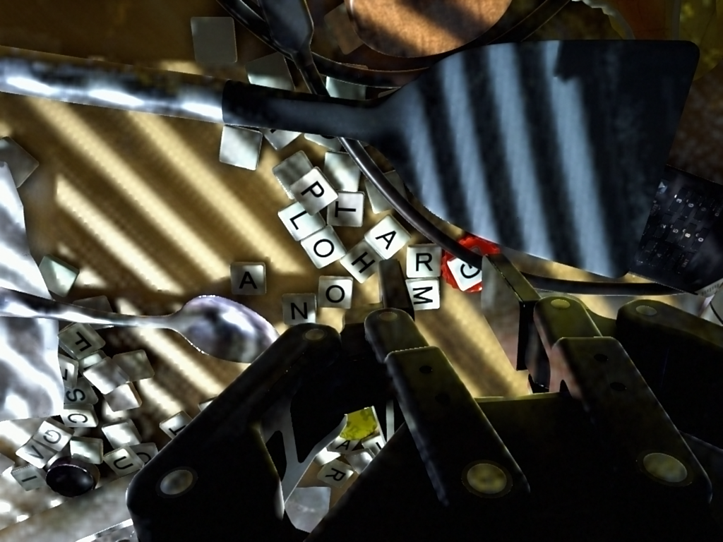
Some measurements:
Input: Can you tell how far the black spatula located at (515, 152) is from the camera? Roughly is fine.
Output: 9in
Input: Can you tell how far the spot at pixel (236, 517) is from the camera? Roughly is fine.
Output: 3in
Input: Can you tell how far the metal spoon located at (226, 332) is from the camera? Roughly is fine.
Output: 12in
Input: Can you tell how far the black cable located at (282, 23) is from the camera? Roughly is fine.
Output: 8in
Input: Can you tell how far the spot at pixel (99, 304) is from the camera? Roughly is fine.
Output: 11in
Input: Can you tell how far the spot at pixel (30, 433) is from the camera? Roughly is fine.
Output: 13in
